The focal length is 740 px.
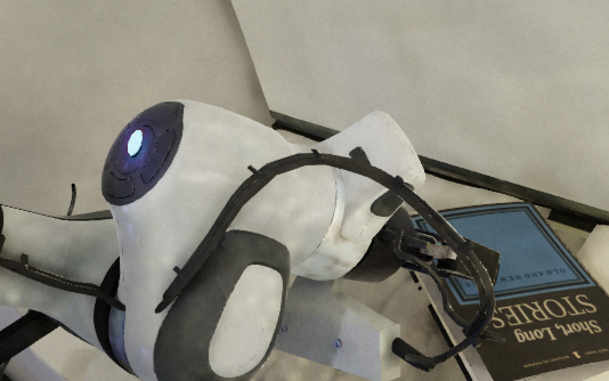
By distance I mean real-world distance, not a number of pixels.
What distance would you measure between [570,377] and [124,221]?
389 mm

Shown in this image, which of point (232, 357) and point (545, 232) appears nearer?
point (232, 357)

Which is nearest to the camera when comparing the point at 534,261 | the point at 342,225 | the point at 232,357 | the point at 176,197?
the point at 176,197

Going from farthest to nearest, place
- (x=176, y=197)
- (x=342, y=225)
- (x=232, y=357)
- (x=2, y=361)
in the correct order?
(x=2, y=361), (x=342, y=225), (x=232, y=357), (x=176, y=197)

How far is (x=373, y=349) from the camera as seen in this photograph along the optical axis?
491 mm

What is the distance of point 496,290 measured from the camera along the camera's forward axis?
657 millimetres

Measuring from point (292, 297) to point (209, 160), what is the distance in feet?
0.560

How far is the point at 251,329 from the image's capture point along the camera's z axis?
0.444m

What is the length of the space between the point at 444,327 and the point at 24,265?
420 millimetres

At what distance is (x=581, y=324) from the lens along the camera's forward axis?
0.624m

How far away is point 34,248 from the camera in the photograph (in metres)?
0.477

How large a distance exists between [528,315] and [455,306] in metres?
0.062

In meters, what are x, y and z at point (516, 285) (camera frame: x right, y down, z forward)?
(0.189, 0.085, 0.663)

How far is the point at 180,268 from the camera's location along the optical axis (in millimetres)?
427

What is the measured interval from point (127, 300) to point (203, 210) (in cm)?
7.3

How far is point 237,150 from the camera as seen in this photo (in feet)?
1.423

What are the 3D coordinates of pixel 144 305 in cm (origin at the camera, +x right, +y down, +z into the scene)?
(-9.2, 6.6, 43.0)

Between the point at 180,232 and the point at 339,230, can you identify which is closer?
the point at 180,232

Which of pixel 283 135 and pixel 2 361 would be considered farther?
pixel 283 135

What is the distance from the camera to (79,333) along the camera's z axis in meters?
0.509

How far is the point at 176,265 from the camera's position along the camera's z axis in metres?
0.426

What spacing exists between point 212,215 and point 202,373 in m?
0.091

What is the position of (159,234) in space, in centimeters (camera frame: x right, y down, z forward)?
(-8.2, 2.5, 42.1)
